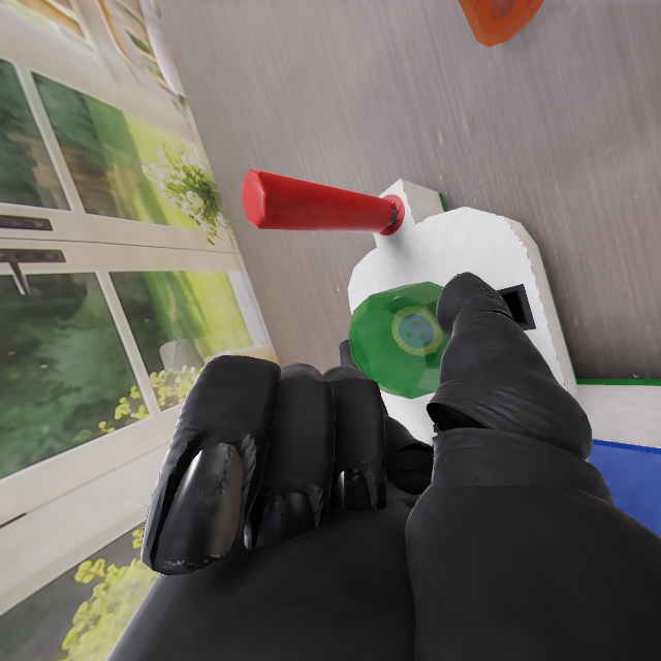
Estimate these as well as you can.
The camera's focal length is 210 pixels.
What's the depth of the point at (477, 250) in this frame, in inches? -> 4.2 inches
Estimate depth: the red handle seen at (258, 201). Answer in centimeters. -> 7.4 centimeters
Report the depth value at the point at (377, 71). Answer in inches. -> 6.9 inches
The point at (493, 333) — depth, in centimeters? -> 5.7 centimeters
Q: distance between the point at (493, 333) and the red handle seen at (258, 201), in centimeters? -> 8.4 centimeters
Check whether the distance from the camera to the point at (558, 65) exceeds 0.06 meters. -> Yes
